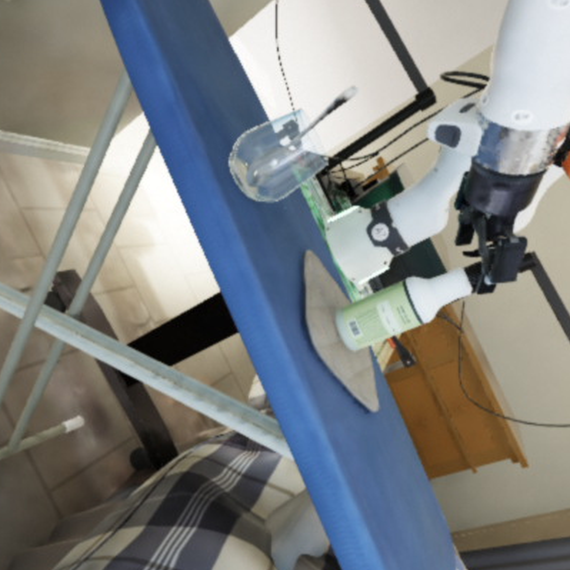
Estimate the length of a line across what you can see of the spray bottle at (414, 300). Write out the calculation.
Physical size ~ 18.8 cm
Edges: (338, 334), (468, 278)
Size in the image = sqrt((468 - 338)**2 + (334 - 278)**2) = 142 px
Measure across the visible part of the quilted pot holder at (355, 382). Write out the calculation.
Physical size ~ 22.9 cm
Edges: (302, 257), (366, 406)
Size in the image = sqrt((366 - 302)**2 + (406 - 257)**2) = 162 px
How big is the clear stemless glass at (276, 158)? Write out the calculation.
Physical size ~ 12.2 cm
Edges: (234, 179), (318, 138)
Size in the image = sqrt((318 - 234)**2 + (179 - 138)**2) = 93 px
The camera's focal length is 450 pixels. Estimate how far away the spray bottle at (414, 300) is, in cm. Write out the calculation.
Depth = focal length * physical size / size in the image = 450 * 18.8 / 142 = 59.6 cm
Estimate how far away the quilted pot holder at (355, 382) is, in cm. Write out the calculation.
Depth = focal length * physical size / size in the image = 450 * 22.9 / 162 = 63.6 cm
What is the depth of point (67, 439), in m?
1.19
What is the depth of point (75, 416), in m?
1.23
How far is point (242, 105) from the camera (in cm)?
68.8
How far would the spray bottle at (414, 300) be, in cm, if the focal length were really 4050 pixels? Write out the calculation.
Depth = focal length * physical size / size in the image = 4050 * 18.8 / 142 = 536.2 cm
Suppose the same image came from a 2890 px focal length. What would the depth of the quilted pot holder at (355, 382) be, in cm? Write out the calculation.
Depth = focal length * physical size / size in the image = 2890 * 22.9 / 162 = 408.5 cm
